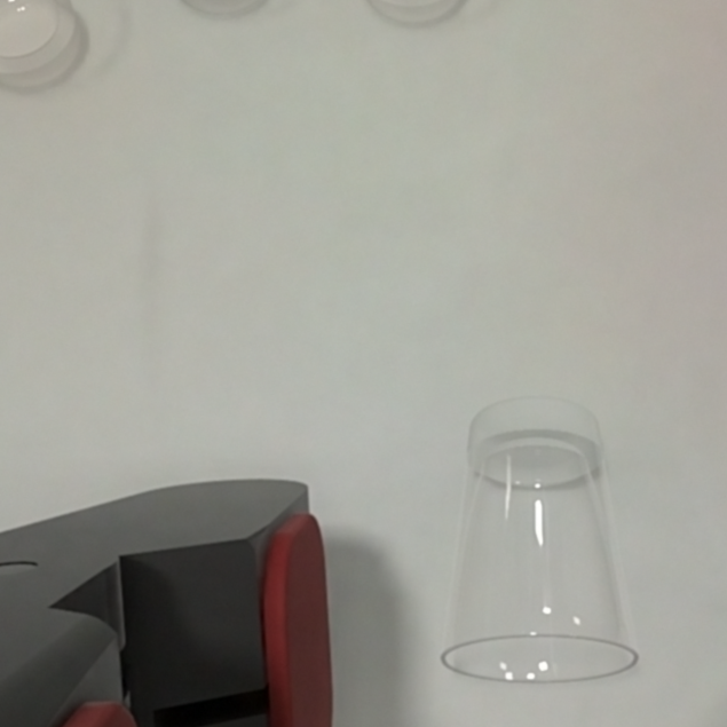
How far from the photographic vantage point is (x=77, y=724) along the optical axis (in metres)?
0.076

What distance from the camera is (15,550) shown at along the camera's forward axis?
121mm

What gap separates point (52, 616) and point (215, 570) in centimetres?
3.6

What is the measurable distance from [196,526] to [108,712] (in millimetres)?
59

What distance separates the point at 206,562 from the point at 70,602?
0.090 ft

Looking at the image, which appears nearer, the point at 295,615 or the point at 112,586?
the point at 112,586

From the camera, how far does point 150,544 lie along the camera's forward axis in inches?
5.03

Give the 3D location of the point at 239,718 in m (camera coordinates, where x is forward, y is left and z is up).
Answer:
(0.128, 0.014, -0.040)

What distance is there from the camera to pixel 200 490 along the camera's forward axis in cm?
16.6

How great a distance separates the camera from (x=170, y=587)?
125 mm

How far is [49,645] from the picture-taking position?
3.30 inches

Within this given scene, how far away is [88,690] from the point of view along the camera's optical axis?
82 millimetres

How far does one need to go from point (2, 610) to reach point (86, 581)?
0.40 inches

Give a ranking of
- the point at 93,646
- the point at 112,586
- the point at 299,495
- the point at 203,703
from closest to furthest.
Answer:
the point at 93,646 < the point at 112,586 < the point at 203,703 < the point at 299,495

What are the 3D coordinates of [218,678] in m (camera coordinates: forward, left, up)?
(0.127, 0.016, -0.035)

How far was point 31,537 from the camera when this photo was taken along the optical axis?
0.449 ft

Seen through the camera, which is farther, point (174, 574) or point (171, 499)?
point (171, 499)
